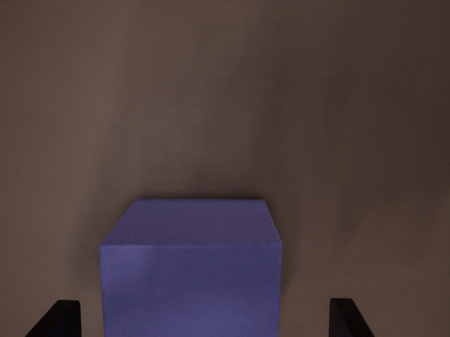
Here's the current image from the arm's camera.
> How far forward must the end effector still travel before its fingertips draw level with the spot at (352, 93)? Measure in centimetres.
~4.1 centimetres
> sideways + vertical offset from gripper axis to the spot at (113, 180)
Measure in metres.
left by 0.046 metres / up by 0.043 metres
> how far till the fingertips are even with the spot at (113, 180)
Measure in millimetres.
~40 millimetres
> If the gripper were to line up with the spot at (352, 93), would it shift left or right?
right
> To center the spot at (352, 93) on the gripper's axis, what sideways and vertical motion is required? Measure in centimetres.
right by 6.2 centimetres / up by 8.3 centimetres
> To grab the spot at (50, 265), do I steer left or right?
left
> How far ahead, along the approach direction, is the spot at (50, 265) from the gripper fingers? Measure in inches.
~1.6 inches
